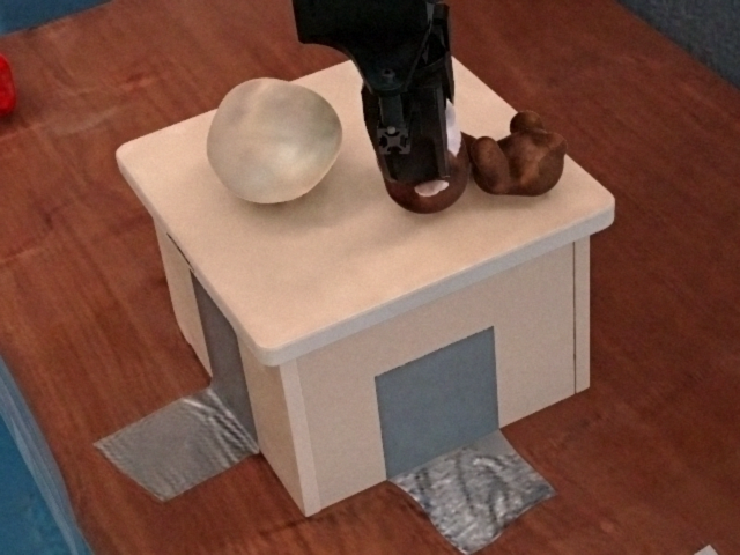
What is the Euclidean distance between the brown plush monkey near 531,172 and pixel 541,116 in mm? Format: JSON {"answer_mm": 235}
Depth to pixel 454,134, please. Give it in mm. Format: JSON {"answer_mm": 594}
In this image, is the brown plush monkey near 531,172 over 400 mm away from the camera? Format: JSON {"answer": true}
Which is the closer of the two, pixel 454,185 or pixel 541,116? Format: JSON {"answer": "pixel 454,185"}
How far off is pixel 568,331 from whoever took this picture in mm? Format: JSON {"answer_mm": 641}
